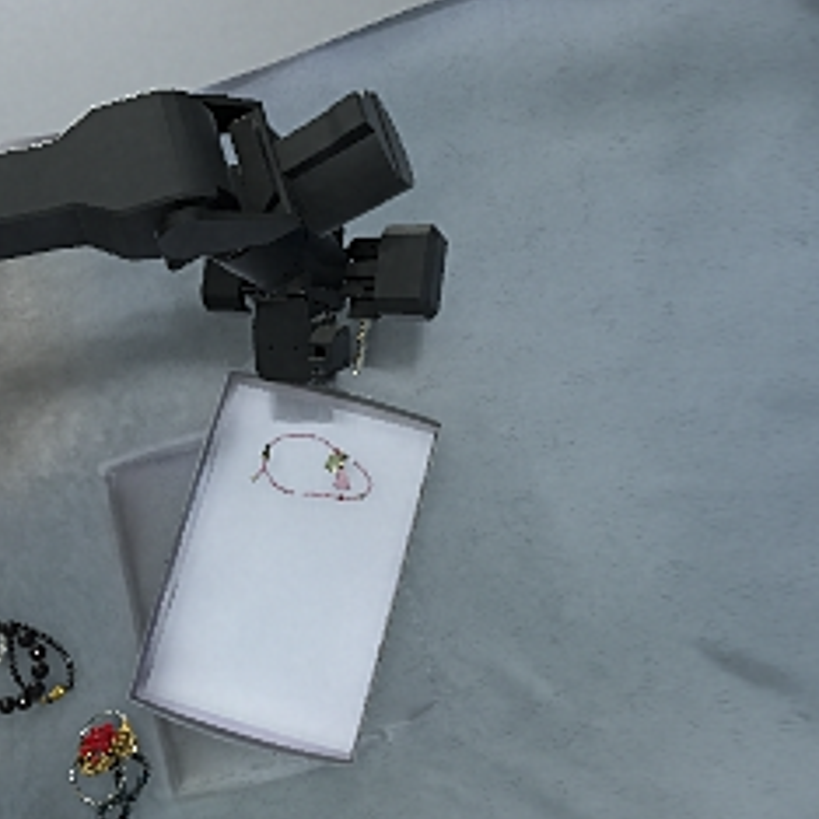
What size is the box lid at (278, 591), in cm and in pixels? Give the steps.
Physical size: about 32.4 cm
Opposite edges: (235, 745), (337, 388)
Size in pixels = sqrt((337 - 235)^2 + (745 - 388)^2) = 371 px
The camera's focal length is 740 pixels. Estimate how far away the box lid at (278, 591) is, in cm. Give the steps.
Distance from the camera = focal length * physical size / size in pixels = 740 * 32.4 / 371 = 64.6 cm
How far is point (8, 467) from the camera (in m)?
0.702
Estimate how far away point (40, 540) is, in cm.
68.9
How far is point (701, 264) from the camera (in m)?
0.698
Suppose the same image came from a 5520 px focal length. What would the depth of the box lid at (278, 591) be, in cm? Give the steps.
Distance from the camera = focal length * physical size / size in pixels = 5520 * 32.4 / 371 = 482.1 cm
